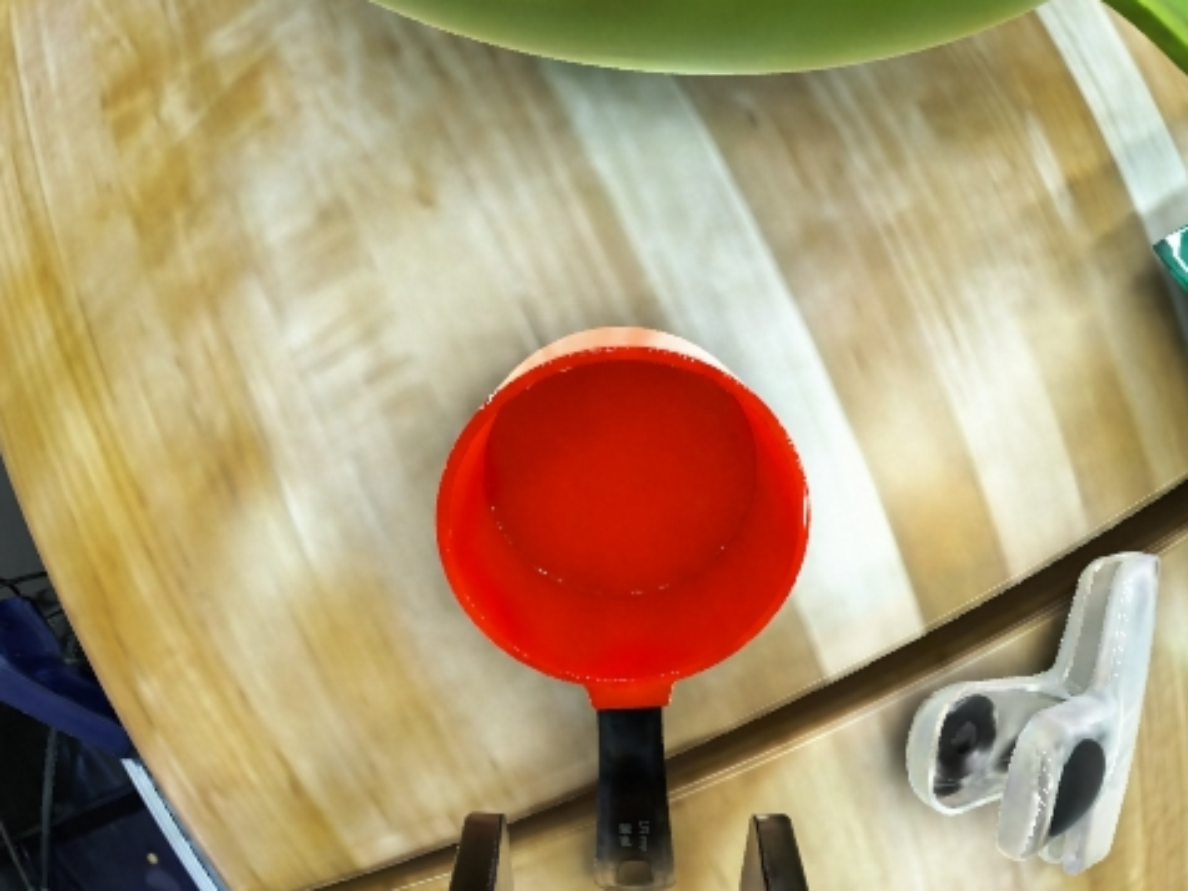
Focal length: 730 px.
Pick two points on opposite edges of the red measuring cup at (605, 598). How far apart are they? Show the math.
Real span ≈ 5.6 cm
Edges: (437, 531), (735, 651)
Span in the image = √((735 - 437)² + (651 - 531)²) = 321 px
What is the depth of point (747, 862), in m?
0.119
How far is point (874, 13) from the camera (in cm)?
6.9
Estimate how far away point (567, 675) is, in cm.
13.1
